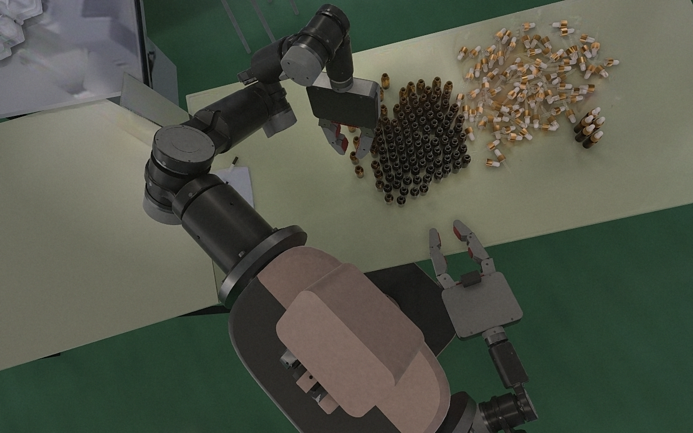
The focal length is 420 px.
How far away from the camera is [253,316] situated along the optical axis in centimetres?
54.1

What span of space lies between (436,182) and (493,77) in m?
0.331

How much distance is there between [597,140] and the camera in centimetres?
102.2

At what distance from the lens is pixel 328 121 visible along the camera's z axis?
93.5cm

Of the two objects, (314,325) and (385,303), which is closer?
(314,325)

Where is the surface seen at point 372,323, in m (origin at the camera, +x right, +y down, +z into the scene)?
(0.022, 0.091, 0.354)

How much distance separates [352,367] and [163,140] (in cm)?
47.9

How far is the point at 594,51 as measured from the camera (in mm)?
1108

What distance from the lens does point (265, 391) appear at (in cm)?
52.8

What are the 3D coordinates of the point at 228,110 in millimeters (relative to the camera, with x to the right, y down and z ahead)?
(-203, -183, 716)

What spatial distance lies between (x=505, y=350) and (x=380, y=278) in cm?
74.2

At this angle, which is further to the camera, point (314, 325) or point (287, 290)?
point (287, 290)

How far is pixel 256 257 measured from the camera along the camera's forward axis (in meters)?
0.576

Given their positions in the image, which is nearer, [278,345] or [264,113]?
[278,345]

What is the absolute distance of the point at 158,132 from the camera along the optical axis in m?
0.648

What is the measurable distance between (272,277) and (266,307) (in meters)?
0.039

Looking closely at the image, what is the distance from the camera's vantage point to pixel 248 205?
0.667m
